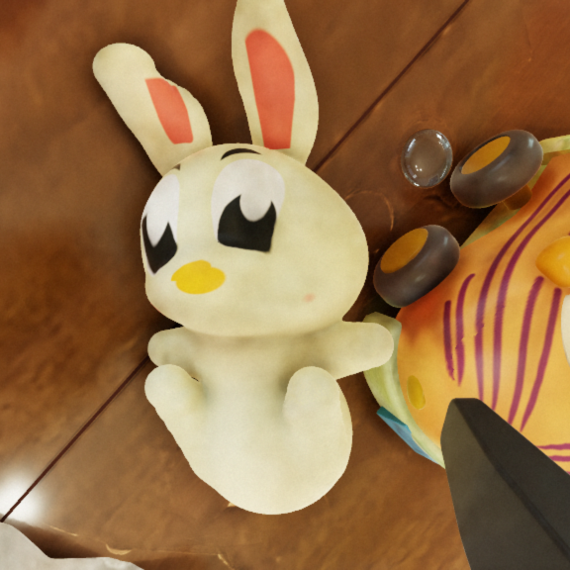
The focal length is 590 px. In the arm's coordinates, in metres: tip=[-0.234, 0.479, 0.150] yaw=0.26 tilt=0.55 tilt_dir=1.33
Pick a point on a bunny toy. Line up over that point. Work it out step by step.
Bunny toy: at (281, 445)
Spot straight below the gripper: (141, 326)
Error right in the picture ≈ 0.028 m
Error up in the picture ≈ -0.023 m
Picture right, in the arm's axes = (cos(yaw), sin(yaw)) = (cos(0.26), sin(0.26)) = (0.966, 0.257)
Picture up, in the arm's axes = (-sin(yaw), cos(yaw)) = (-0.257, 0.966)
Move = error right × picture right + error up × picture up = 0.028 × (0.966, 0.257) + (-0.023) × (-0.257, 0.966) = (0.033, -0.015) m
Goal = tip + move = (-0.234, 0.479) + (0.033, -0.015) = (-0.201, 0.464) m
Distance to move = √(0.033² + (-0.015)²) = 0.036 m
Already lined up (within 0.02 m)? 0.036 ≥ 0.02, so no
